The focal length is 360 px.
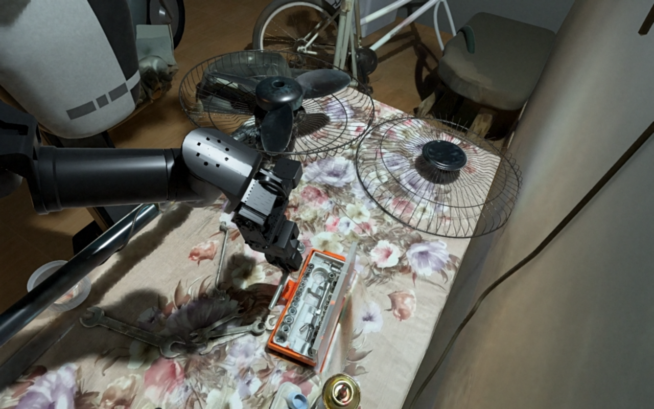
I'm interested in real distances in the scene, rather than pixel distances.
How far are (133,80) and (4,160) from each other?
50.4 centimetres

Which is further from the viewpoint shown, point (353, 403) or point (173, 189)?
point (353, 403)

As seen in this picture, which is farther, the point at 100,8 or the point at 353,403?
the point at 100,8

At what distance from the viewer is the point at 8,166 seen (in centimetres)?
36.3

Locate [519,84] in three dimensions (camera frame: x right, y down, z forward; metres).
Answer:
(1.092, -0.681, 2.020)

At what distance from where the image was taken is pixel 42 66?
0.618m

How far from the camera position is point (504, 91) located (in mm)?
1961

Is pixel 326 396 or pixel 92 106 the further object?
pixel 92 106

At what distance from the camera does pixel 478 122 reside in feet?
7.267

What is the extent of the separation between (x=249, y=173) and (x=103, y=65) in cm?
46.6

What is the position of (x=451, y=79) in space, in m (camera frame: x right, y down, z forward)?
(0.724, -0.724, 2.067)

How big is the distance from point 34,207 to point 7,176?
6.7 cm

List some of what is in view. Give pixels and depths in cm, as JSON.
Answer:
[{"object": "black pedestal fan", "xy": [281, 99], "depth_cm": 90.7}, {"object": "offset ring spanner", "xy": [224, 224], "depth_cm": 89.6}, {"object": "orange socket case", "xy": [283, 344], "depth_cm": 71.7}, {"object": "large open end wrench", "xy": [131, 331], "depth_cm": 72.9}]

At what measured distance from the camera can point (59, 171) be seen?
1.344ft

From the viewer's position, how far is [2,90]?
24.87 inches

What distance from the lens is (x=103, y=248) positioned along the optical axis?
2.033 feet

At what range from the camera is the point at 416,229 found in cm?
95.2

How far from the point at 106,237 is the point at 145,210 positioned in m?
0.085
